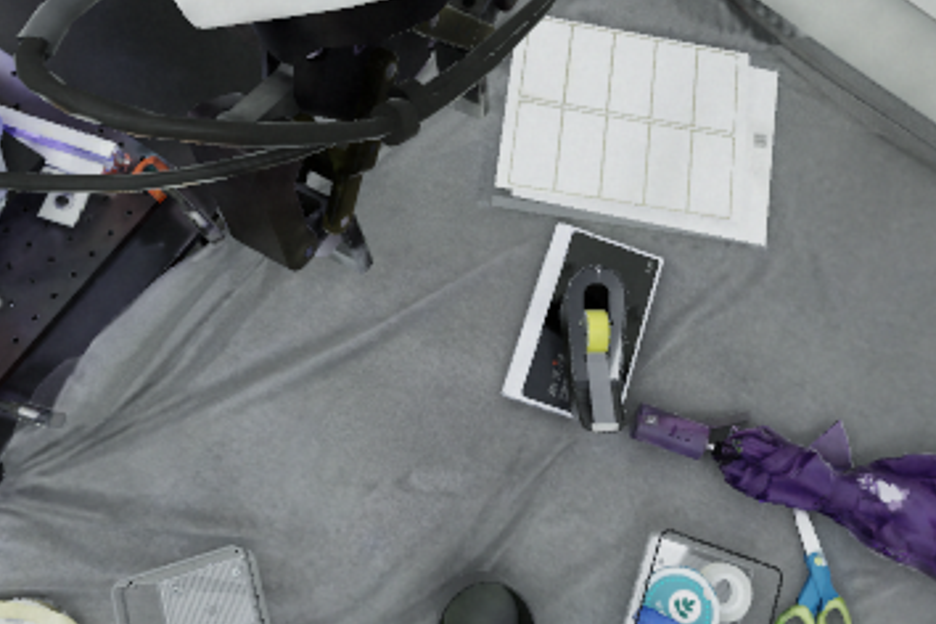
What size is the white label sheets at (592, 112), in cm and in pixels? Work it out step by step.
Physical size ≈ 27.8 cm
Opposite edges: (508, 99), (745, 136)
Size in pixels = sqrt((745 - 508)^2 + (136 - 99)^2) = 240 px
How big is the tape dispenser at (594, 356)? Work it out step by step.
Physical size ≈ 16.1 cm
Opposite edges: (594, 265), (594, 433)
Size in pixels = 433 - 265 = 168 px
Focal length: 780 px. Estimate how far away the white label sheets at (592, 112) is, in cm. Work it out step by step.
Depth = focal length * physical size / size in pixels = 780 * 27.8 / 240 = 90.3 cm
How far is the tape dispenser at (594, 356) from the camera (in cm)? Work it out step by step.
Depth = focal length * physical size / size in pixels = 780 * 16.1 / 168 = 74.8 cm
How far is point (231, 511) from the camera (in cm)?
72.9
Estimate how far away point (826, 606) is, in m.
0.79
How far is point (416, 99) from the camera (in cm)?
20.0
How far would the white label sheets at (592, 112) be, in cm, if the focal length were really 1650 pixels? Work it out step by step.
Depth = focal length * physical size / size in pixels = 1650 * 27.8 / 240 = 191.1 cm
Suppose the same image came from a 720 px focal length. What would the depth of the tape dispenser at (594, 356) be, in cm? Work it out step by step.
Depth = focal length * physical size / size in pixels = 720 * 16.1 / 168 = 69.0 cm
